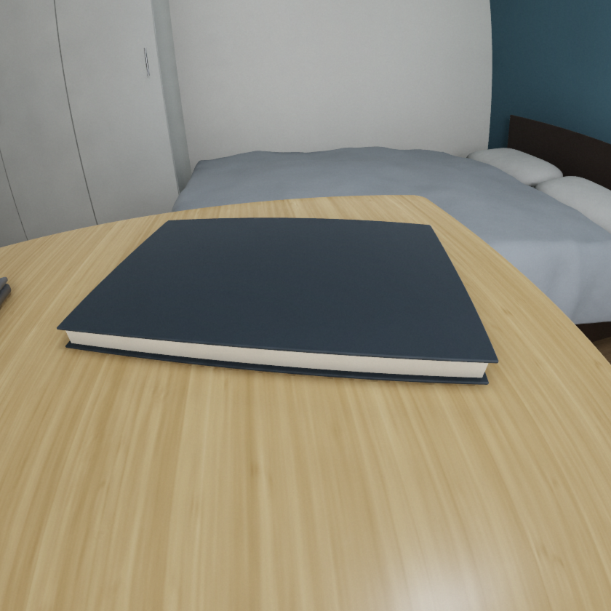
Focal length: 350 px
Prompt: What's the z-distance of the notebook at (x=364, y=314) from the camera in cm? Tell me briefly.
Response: Around 15.6 cm.

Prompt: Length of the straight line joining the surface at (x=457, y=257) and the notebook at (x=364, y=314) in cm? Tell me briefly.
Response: Best guess: 12.5 cm.

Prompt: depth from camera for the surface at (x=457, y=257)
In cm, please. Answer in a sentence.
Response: I'd estimate 23.9 cm.

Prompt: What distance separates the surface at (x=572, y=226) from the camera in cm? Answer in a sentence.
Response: I'd say 95.0 cm.

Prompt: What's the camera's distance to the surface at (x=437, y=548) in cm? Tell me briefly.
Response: Roughly 8.3 cm.

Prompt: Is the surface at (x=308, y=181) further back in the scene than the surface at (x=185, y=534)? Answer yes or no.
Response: Yes.

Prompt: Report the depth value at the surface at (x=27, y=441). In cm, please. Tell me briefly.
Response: About 10.5 cm from the camera.

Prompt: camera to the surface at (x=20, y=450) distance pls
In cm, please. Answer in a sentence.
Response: Its depth is about 10.1 cm.

